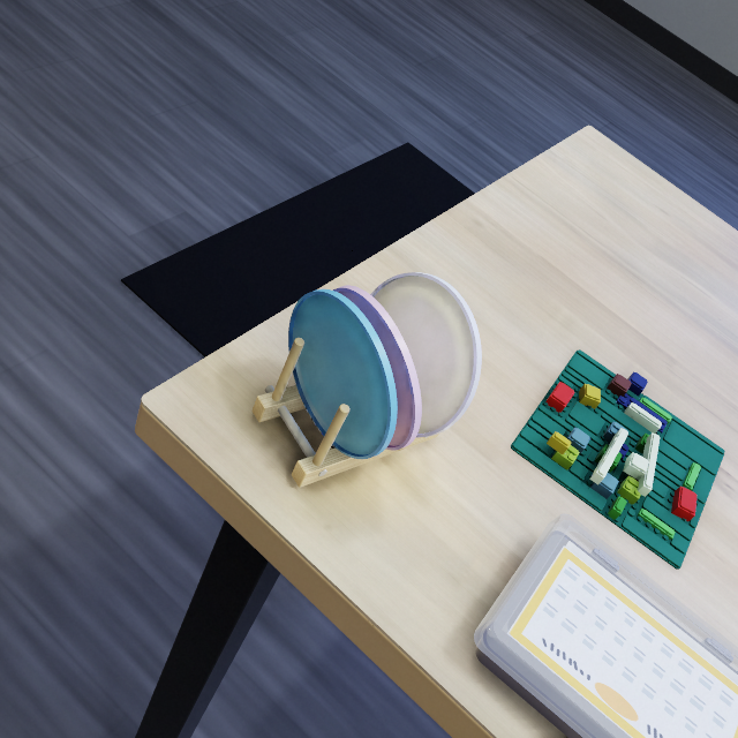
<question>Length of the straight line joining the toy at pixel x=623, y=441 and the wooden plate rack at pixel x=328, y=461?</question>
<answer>approx 262 mm</answer>
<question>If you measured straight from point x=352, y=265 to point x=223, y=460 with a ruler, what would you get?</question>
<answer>approx 1627 mm</answer>
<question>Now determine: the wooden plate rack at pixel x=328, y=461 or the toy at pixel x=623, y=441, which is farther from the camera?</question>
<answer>I'd go with the toy.</answer>
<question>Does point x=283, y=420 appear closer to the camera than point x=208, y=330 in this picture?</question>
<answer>yes</answer>
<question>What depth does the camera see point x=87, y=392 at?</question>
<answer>I'd say 1686 mm.</answer>
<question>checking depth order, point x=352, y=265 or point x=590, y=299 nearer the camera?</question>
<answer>The closer one is point x=590, y=299.</answer>
